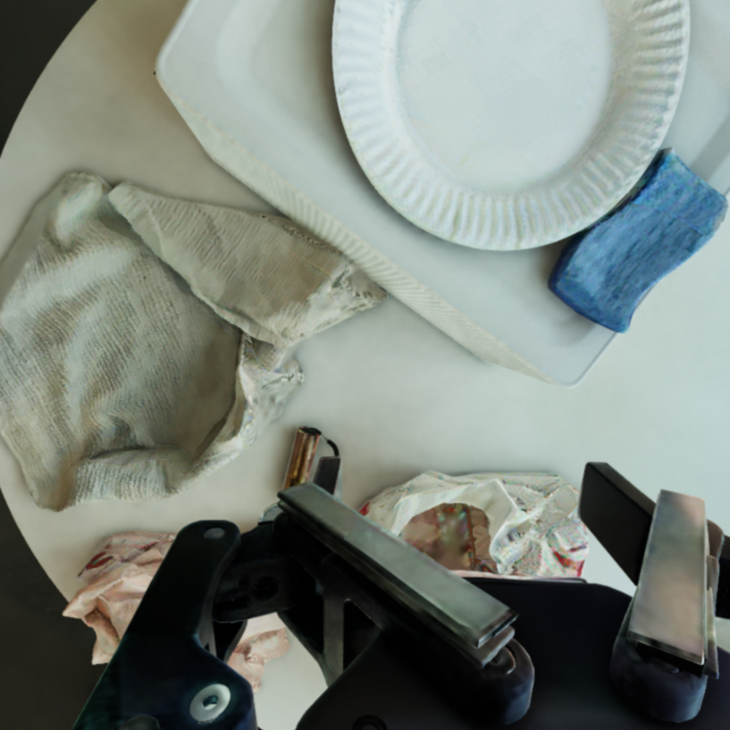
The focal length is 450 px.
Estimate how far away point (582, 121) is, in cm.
29.9
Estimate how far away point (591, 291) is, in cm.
31.6
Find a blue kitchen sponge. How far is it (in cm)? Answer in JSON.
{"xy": [603, 271], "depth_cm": 31.0}
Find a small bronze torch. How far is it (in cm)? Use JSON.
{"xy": [298, 459], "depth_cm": 46.8}
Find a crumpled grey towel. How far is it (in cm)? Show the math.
Position in the image: (101, 349)
Endpoints: (19, 464), (247, 210)
Span in pixels = sqrt((247 - 19)^2 + (464 - 210)^2) = 341 px
True span: about 33.8 cm
Distance = focal length * true span / span in pixels = 450 * 33.8 / 341 = 44.6 cm
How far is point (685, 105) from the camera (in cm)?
30.6
